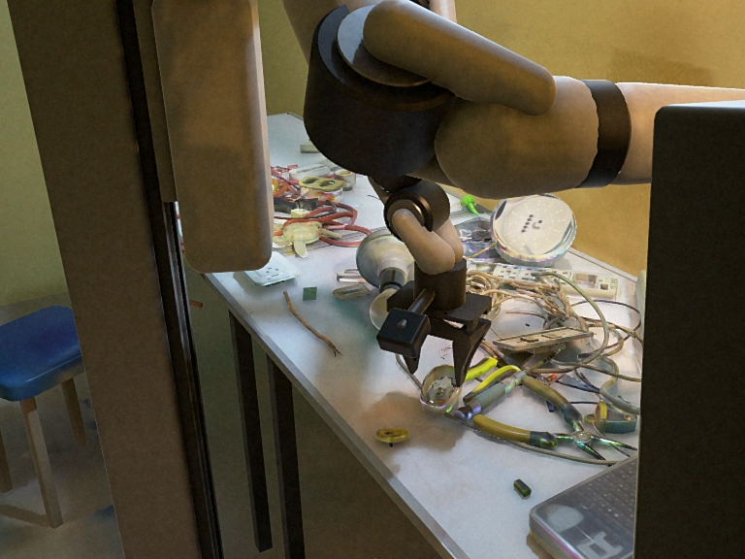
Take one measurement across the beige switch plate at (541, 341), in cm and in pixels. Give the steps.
Actual span ≈ 11.5 cm
Opposite edges: (506, 348), (593, 332)
Apparent span = √((593 − 506)² + (348 − 332)²) = 88 px
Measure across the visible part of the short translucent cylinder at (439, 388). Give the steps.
Actual span ≈ 4.5 cm
Opposite edges: (423, 380), (458, 398)
Apparent span = √((458 − 423)² + (398 − 380)²) = 39 px
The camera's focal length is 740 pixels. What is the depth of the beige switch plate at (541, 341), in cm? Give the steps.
Depth = focal length × actual span ÷ apparent span = 740 × 11.5 ÷ 88 = 96.7 cm
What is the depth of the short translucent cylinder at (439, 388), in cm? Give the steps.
Depth = focal length × actual span ÷ apparent span = 740 × 4.5 ÷ 39 = 85.4 cm
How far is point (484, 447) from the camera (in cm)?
78.8
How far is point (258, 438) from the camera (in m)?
1.542
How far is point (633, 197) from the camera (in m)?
1.155
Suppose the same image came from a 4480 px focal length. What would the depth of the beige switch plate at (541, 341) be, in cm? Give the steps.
Depth = focal length × actual span ÷ apparent span = 4480 × 11.5 ÷ 88 = 585.5 cm
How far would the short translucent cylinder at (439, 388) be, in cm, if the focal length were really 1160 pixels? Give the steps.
Depth = focal length × actual span ÷ apparent span = 1160 × 4.5 ÷ 39 = 133.8 cm
